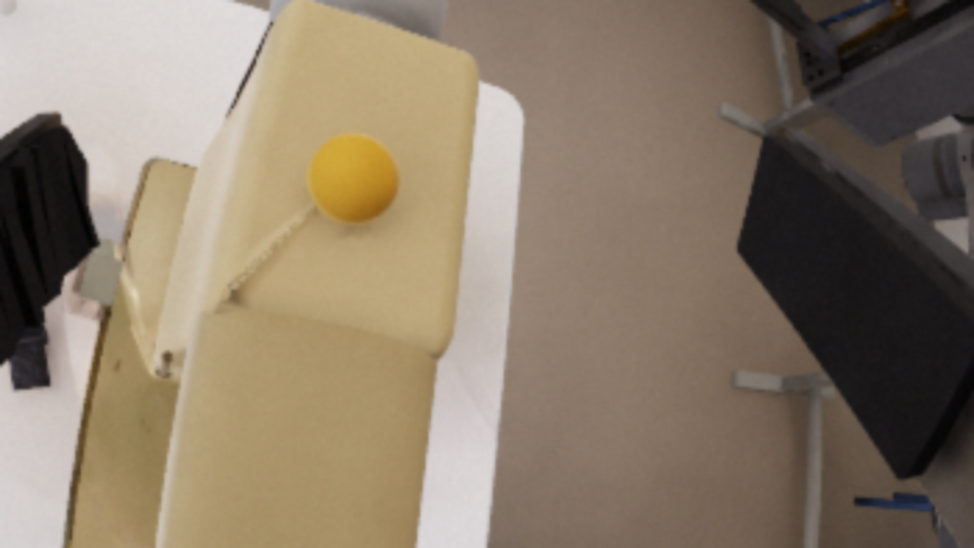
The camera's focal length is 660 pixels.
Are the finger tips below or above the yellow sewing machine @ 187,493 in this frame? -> Above
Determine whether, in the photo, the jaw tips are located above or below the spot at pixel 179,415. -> Above
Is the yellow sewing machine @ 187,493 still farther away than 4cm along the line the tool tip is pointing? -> No
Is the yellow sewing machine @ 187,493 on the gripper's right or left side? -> left
